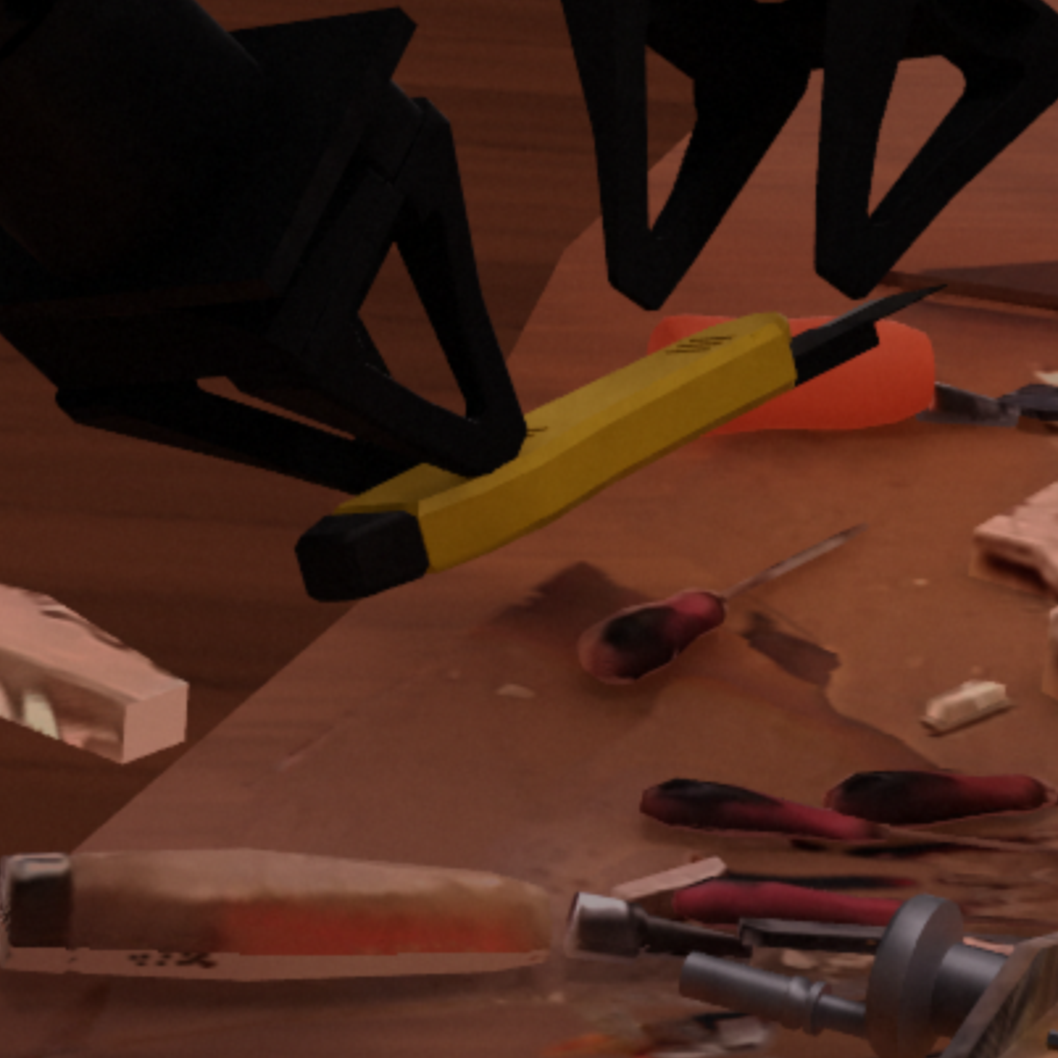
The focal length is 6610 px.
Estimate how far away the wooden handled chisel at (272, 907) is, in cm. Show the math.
Real size ≈ 2.9 cm
Opposite edges: (272, 850), (272, 979)
Size in pixels = 979 - 850 = 129 px
Depth = focal length · real size / size in pixels = 6610 · 2.9 / 129 = 148.6 cm
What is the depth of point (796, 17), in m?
1.44
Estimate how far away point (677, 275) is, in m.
1.42
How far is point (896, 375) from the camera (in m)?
1.81
